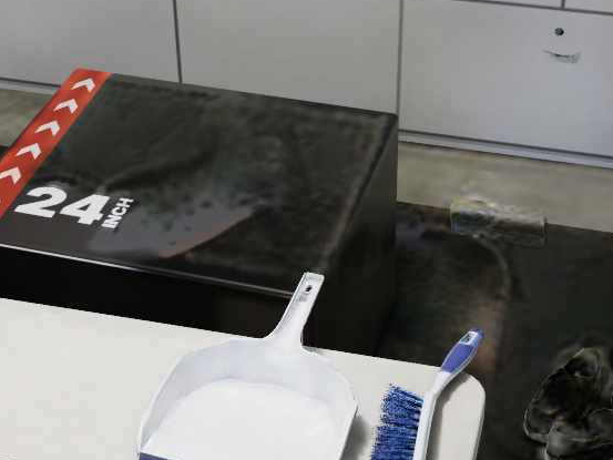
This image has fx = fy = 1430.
**need distance the surface at (174, 232) to the white dustpan at (215, 418)
I need it in metres. Roughly is fine. Just the number.**
1.0

**please estimate depth for the surface at (387, 149)
I need it in metres. Roughly is fine. Just the number.**
3.0

**is the surface at (50, 407) more distant from the lens than the surface at (84, 278)
Answer yes or no.**
No

**I want to know how far the surface at (206, 98) is from the camera. I need it in metres. Roughly is fine. Just the number.**
3.1

